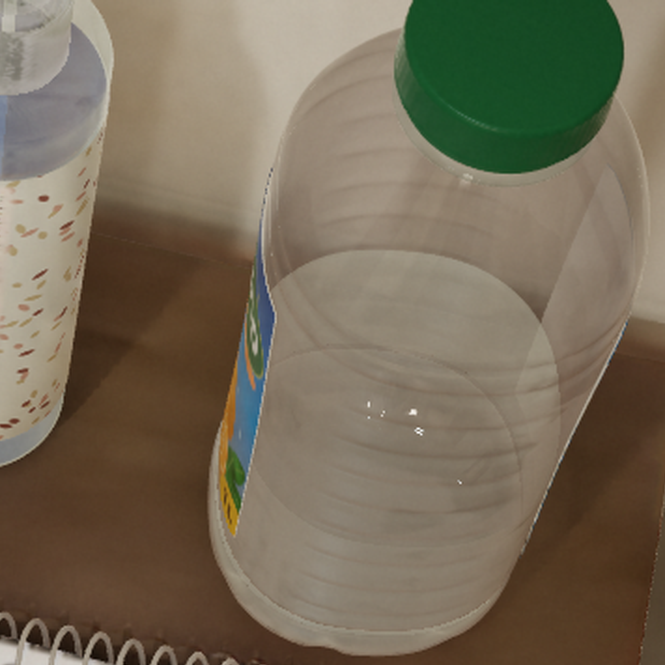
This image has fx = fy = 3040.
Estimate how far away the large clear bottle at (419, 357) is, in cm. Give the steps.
Actual size ≈ 7.7 cm
Edges: (246, 305), (586, 408)
Apparent size = √((586 − 246)² + (408 − 305)²) = 355 px
Depth = focal length × actual size ÷ apparent size = 3040 × 7.7 ÷ 355 = 65.9 cm
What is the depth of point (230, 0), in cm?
74.4
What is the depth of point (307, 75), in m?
0.766
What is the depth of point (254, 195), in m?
0.823
